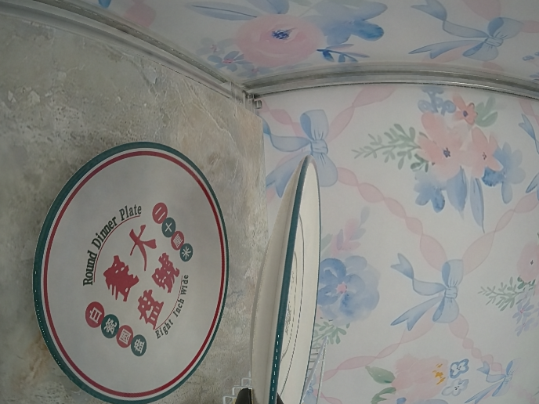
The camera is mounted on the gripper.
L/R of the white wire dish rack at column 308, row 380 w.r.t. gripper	right
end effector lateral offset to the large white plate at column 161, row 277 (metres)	left 0.073
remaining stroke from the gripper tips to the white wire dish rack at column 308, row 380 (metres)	0.123
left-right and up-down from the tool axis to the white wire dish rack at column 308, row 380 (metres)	right 0.065, then down 0.146
